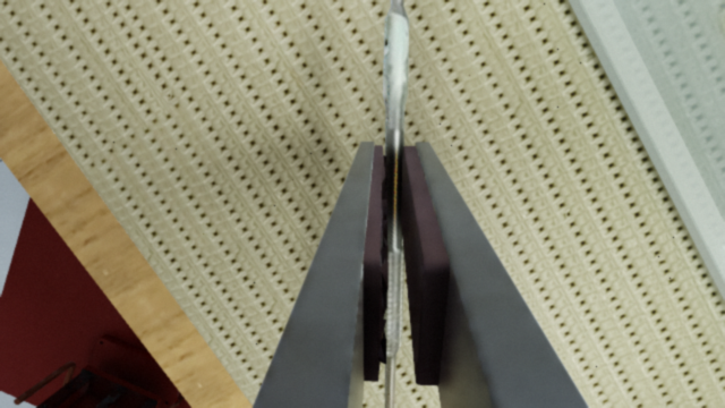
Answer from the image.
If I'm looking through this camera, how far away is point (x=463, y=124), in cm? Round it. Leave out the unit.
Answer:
13
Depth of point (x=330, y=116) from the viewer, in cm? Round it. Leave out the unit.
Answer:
13
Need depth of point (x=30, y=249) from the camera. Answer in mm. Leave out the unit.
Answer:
670
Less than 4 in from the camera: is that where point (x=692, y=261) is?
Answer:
Nope.
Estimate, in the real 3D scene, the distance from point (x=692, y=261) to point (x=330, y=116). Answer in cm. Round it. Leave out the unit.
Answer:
13
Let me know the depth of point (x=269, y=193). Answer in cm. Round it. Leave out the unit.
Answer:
13
